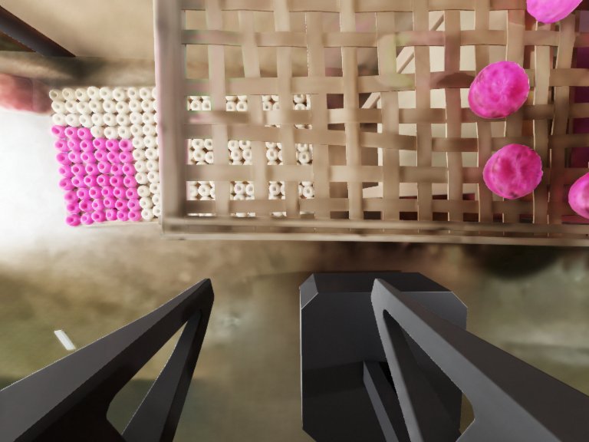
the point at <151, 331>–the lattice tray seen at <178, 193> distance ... 21.8 cm
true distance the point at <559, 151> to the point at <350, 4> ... 30.8 cm
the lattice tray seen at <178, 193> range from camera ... 25.1 cm
